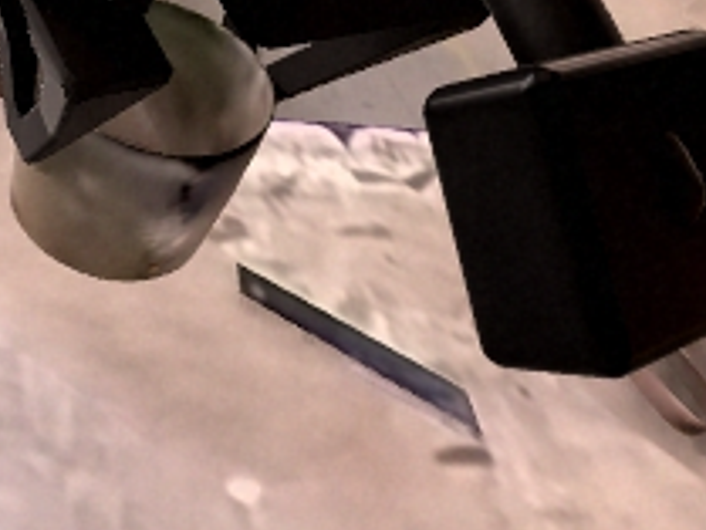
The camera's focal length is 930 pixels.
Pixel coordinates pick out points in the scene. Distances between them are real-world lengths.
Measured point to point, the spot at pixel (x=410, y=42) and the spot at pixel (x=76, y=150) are 7.9 centimetres apart.
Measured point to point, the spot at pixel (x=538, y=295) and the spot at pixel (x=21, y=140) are 13.1 centimetres apart.
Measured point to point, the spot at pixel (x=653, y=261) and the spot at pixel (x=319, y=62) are 11.4 centimetres apart.
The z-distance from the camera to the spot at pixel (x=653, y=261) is 13.8 centimetres.
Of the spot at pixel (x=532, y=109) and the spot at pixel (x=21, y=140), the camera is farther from the spot at pixel (x=21, y=140).
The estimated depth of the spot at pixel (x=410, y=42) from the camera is 21.2 centimetres.
